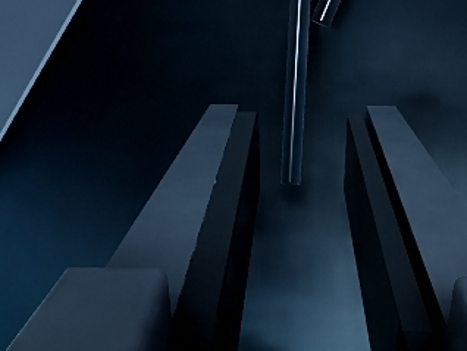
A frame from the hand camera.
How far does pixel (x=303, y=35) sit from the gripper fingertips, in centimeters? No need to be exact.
2
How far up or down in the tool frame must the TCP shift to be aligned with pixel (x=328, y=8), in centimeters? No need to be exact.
up by 2
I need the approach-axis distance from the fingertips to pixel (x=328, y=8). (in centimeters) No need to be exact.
2
